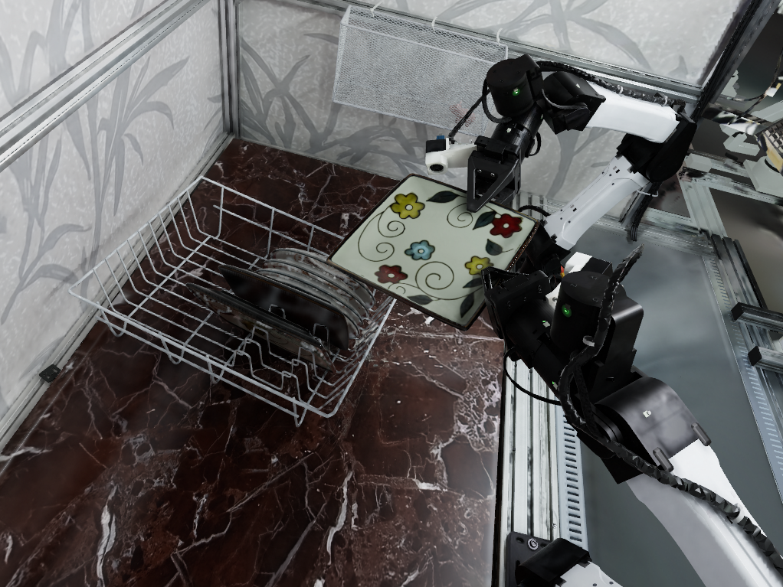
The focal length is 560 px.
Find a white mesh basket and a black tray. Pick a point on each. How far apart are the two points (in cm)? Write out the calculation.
White mesh basket: pixel (339, 53), depth ≈ 112.1 cm
Black tray: pixel (255, 314), depth ≈ 74.3 cm
Difference in the image plane ≈ 47.6 cm
Depth difference = 112.1 - 74.3 = 37.8 cm
Total distance = √(difference in the image plane² + depth difference²) = √(47.6² + 37.8²) = 60.8 cm
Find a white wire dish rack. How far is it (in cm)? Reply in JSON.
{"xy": [305, 406], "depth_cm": 77.2}
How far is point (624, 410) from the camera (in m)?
0.472
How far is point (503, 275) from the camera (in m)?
0.671
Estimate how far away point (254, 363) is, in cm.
93.3
